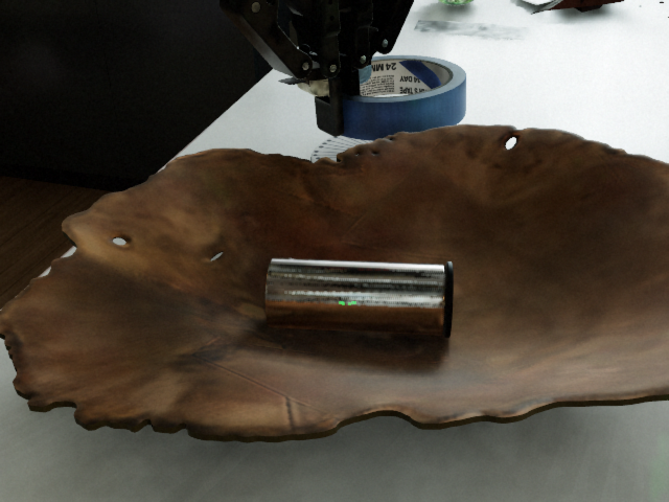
pixel 654,251 depth (inches): 14.3
the metal cylinder at 335,300 camera depth (inches): 13.8
pixel 102,65 depth (from camera) (inches): 74.1
range to pixel 437,449 (inches): 12.6
the metal cylinder at 335,300 distance from pixel 264,138 (inches): 10.4
deeper of pixel 461,479 and pixel 7,293: pixel 7,293
straight-line distance pixel 437,449 to pixel 7,293 (inches): 63.7
farther from viewpoint pixel 264,138 vs pixel 48,143: pixel 48,143
